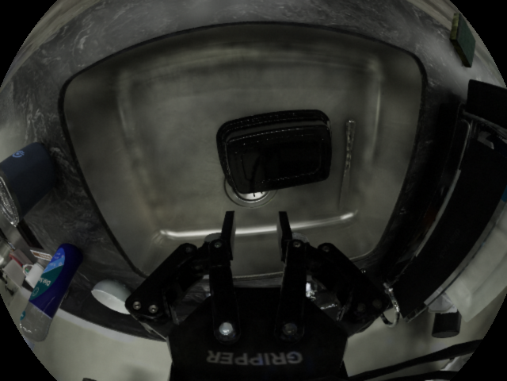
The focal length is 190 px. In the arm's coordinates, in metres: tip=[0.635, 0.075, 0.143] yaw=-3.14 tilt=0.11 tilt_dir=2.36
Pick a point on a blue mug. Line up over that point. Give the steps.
Blue mug: at (44, 182)
Where the gripper would land: (247, 151)
Offset right in the picture ≈ -0.309 m
Offset up in the picture ≈ 0.035 m, ignoring height (the point only appears below the landing spot because of the viewpoint)
Picture right, in the arm's axes = (cos(yaw), sin(yaw)) = (cos(-3.14), sin(-3.14)) = (-1.000, -0.002)
Picture up, in the arm's axes = (-sin(yaw), cos(yaw)) = (0.002, -1.000)
Move = offset right × picture right + offset up × picture up = -0.309 × (-1.000, -0.002) + 0.035 × (0.002, -1.000) = (0.309, -0.034) m
New position = tip + move = (0.635, 0.075) + (0.309, -0.034) = (0.944, 0.041) m
Distance to move = √(0.309² + (-0.034)²) = 0.311 m
Lined up before the move (within 0.02 m)? 0.311 ≥ 0.02, so no
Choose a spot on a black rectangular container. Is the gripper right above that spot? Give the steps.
Black rectangular container: at (288, 150)
Where the gripper would land: (247, 151)
Offset right in the picture ≈ 0.069 m
Offset up in the picture ≈ 0.003 m
Picture right, in the arm's axes = (cos(yaw), sin(yaw)) = (cos(-3.14), sin(-3.14)) = (-1.000, -0.002)
Picture up, in the arm's axes = (-sin(yaw), cos(yaw)) = (0.002, -1.000)
Move = offset right × picture right + offset up × picture up = 0.069 × (-1.000, -0.002) + 0.003 × (0.002, -1.000) = (-0.069, -0.003) m
New position = tip + move = (0.635, 0.075) + (-0.069, -0.003) = (0.566, 0.072) m
Distance to move = √((-0.069)² + (-0.003)²) = 0.069 m
Lined up (within 0.02 m)? 0.069 ≥ 0.02, so no
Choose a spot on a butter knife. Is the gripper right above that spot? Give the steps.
Butter knife: at (352, 128)
Where the gripper would land: (247, 151)
Offset right in the picture ≈ 0.211 m
Offset up in the picture ≈ 0.041 m
Picture right, in the arm's axes = (cos(yaw), sin(yaw)) = (cos(-3.14), sin(-3.14)) = (-1.000, -0.002)
Picture up, in the arm's axes = (-sin(yaw), cos(yaw)) = (0.002, -1.000)
Move = offset right × picture right + offset up × picture up = 0.211 × (-1.000, -0.002) + 0.041 × (0.002, -1.000) = (-0.211, -0.041) m
New position = tip + move = (0.635, 0.075) + (-0.211, -0.041) = (0.424, 0.034) m
Distance to move = √((-0.211)² + (-0.041)²) = 0.215 m
Lined up (within 0.02 m)? 0.215 ≥ 0.02, so no
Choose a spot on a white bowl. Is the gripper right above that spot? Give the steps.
White bowl: at (115, 290)
Where the gripper would land: (247, 151)
Offset right in the picture ≈ -0.306 m
Offset up in the picture ≈ -0.238 m
Picture right, in the arm's axes = (cos(yaw), sin(yaw)) = (cos(-3.14), sin(-3.14)) = (-1.000, -0.002)
Picture up, in the arm's axes = (-sin(yaw), cos(yaw)) = (0.002, -1.000)
Move = offset right × picture right + offset up × picture up = -0.306 × (-1.000, -0.002) + (-0.238) × (0.002, -1.000) = (0.306, 0.239) m
New position = tip + move = (0.635, 0.075) + (0.306, 0.239) = (0.941, 0.314) m
Distance to move = √(0.306² + 0.239²) = 0.388 m
Lined up (within 0.02 m)? 0.388 ≥ 0.02, so no
